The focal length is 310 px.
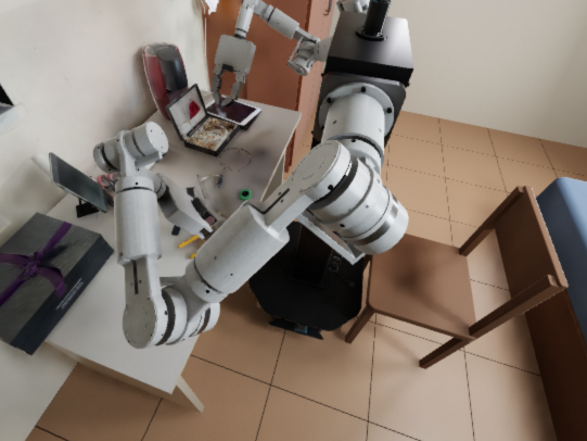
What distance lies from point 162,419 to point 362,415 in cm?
83.8

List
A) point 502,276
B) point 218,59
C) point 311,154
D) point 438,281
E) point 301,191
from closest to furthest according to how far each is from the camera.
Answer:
point 301,191 < point 311,154 < point 218,59 < point 438,281 < point 502,276

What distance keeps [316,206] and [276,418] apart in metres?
1.25

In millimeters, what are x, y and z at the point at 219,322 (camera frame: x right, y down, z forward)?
(-376, 495, 1574)

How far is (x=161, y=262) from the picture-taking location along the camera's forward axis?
91.6 cm

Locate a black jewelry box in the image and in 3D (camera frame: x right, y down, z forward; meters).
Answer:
(177,102), at (-0.464, -0.473, 1.144)

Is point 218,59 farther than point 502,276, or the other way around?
point 502,276

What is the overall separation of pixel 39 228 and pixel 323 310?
1087 millimetres

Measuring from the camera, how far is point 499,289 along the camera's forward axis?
6.105 feet

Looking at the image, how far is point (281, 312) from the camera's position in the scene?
1375 millimetres

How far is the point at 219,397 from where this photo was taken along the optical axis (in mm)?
1393

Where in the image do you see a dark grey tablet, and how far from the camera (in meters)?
(90, 188), 0.949 meters

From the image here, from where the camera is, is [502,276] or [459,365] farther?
[502,276]

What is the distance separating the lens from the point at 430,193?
2.27m

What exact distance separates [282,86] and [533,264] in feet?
4.61

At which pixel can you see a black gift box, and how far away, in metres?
[81, 277], 0.822 metres

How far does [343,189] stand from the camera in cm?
42.9

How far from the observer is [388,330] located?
1649mm

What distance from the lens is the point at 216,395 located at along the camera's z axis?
1394 millimetres

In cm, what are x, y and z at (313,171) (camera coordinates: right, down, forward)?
(2.7, -7.4, 43.9)
